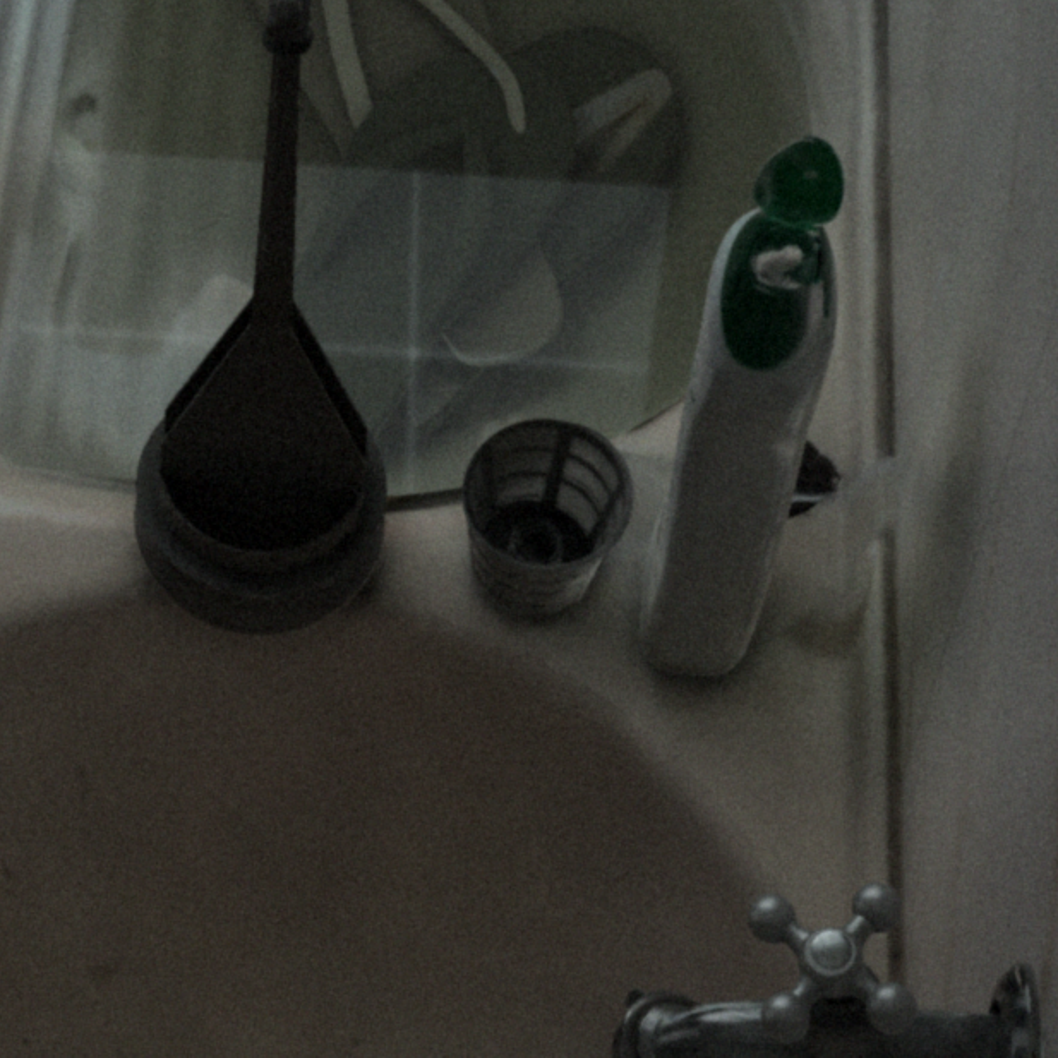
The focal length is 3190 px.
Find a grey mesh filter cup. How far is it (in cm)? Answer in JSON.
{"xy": [518, 516], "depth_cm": 127.5}
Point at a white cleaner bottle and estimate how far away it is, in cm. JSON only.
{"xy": [743, 340], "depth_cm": 105.5}
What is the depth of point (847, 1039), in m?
0.87
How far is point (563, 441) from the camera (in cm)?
124.2
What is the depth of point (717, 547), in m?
1.16
